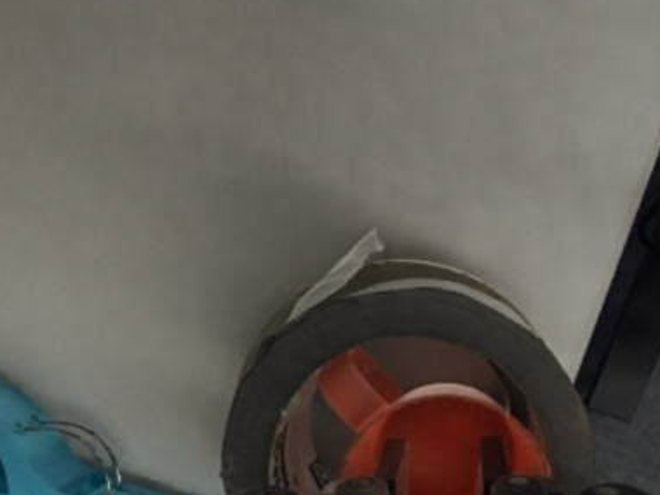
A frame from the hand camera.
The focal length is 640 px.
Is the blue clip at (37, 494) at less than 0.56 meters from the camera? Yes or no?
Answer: yes
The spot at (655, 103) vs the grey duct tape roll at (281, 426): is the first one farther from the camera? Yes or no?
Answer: yes
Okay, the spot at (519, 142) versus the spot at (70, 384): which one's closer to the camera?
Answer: spot at (519, 142)
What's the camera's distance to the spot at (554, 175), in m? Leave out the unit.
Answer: 0.227
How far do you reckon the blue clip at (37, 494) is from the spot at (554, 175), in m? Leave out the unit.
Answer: 0.218
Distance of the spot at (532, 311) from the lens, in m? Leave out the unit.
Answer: 0.228
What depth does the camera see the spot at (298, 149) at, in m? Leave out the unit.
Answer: 0.246
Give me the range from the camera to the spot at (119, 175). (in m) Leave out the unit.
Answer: 0.260
